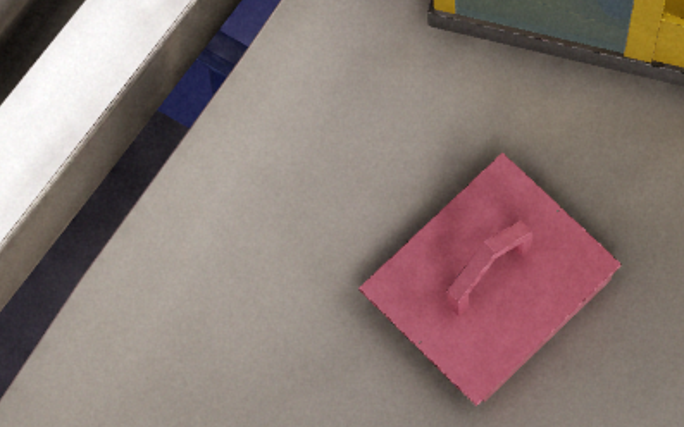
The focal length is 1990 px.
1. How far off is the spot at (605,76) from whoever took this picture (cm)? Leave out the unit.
73.2
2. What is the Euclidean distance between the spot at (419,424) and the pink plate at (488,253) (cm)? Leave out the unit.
7.1
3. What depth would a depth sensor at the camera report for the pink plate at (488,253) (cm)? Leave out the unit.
66.8
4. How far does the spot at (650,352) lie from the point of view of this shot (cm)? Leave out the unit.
70.1
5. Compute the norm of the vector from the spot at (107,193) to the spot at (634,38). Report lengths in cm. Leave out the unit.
92.8
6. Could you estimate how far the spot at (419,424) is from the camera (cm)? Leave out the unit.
69.9
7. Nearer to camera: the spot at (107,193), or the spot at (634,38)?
spot at (634,38)
